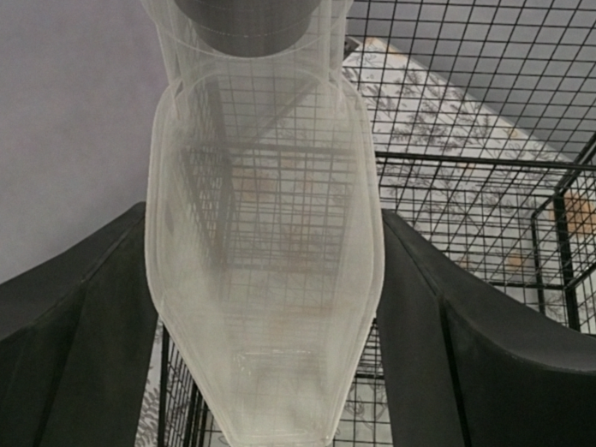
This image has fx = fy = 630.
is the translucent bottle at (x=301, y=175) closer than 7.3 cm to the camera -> no
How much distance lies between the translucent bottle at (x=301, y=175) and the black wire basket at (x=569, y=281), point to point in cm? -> approx 39.2 cm
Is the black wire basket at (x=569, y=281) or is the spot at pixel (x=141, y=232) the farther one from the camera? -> It would be the black wire basket at (x=569, y=281).
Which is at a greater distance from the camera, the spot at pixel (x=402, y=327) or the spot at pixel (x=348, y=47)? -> The spot at pixel (x=348, y=47), it's more distant.
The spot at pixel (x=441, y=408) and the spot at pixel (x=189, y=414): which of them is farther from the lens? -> the spot at pixel (x=189, y=414)
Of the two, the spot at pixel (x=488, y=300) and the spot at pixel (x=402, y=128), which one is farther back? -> Farther: the spot at pixel (x=402, y=128)
